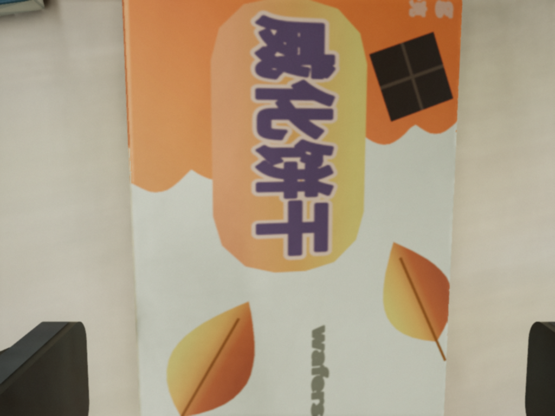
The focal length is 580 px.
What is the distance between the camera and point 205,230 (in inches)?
5.58

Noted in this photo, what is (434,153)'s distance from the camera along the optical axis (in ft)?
0.501

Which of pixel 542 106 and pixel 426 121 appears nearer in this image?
pixel 426 121

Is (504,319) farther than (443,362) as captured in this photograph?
Yes

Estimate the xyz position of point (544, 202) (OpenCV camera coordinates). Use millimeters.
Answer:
(103, -2, 224)

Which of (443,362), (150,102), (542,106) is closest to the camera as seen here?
(150,102)

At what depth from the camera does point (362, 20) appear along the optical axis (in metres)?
0.144

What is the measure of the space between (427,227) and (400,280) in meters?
0.016

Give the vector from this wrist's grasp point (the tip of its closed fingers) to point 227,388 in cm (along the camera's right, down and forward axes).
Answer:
(-1.8, 1.5, 3.0)

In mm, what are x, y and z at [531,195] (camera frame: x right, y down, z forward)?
(97, -5, 222)

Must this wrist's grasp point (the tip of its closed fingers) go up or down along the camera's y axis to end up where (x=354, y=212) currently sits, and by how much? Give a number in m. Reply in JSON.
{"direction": "up", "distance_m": 0.029}

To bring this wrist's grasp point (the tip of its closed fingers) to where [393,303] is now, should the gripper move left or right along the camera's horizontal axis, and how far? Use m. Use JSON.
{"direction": "right", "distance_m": 0.025}

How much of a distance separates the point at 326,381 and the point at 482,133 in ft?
0.375

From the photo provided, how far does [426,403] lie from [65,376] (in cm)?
10.3

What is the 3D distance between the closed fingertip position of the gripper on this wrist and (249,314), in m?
0.032

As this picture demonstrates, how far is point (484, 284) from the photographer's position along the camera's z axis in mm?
223

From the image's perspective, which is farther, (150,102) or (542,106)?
(542,106)

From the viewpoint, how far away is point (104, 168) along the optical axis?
0.189 metres

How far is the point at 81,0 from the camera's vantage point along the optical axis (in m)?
0.181

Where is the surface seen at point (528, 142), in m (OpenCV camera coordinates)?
(0.095, -0.025, 0.219)

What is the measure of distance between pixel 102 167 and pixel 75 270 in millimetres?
35

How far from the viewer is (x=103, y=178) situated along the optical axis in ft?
0.621

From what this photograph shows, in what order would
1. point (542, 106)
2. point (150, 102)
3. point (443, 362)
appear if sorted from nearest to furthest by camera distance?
1. point (150, 102)
2. point (443, 362)
3. point (542, 106)

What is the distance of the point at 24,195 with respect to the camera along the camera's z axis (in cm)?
18.5

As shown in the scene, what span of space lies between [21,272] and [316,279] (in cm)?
10.0

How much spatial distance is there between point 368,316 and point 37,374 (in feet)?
0.294

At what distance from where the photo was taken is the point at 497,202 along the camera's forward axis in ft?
0.721
